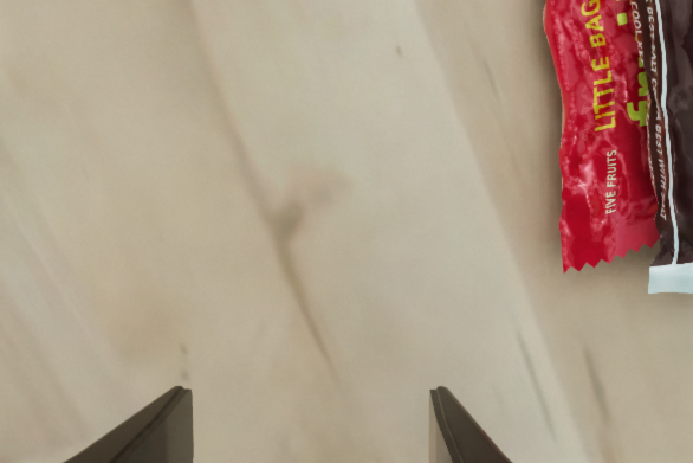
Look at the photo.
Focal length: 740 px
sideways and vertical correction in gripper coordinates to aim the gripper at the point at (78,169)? Left by 2.1 inches / up by 1.5 inches.
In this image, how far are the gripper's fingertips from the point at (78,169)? 3.2 inches.
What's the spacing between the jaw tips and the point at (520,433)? 2.9 inches.
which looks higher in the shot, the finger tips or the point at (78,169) The point at (78,169).
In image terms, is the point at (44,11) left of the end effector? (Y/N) Y.
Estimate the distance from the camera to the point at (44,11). 5.9 inches.
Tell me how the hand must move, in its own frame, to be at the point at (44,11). Left by 2.2 inches / up by 2.8 inches / forward by 1.7 inches.
